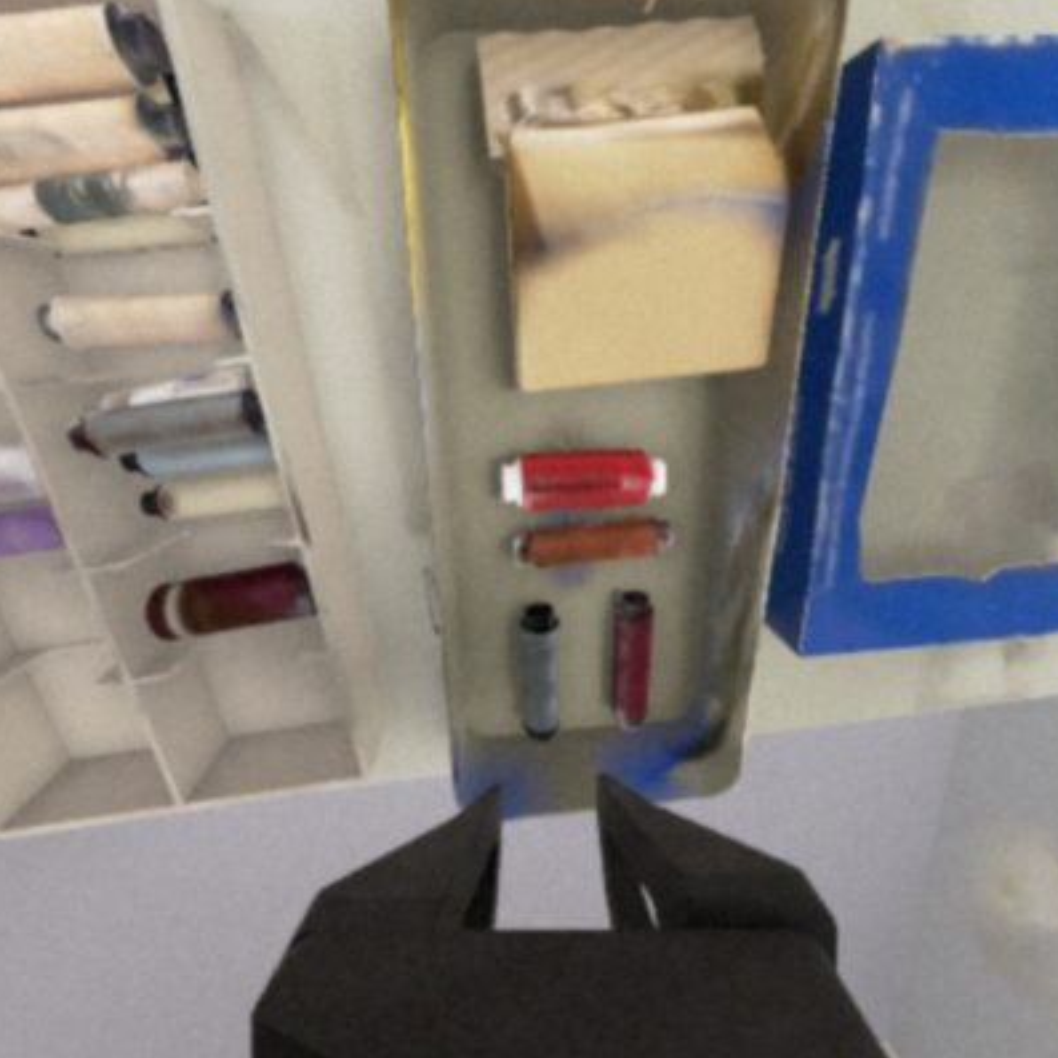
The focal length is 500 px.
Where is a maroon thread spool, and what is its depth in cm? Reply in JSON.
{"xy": [627, 635], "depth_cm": 19.7}
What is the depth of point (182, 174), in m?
0.130
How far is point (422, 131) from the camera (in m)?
0.155
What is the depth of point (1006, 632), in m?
0.192
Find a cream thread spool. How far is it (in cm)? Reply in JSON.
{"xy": [99, 49], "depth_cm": 11.8}
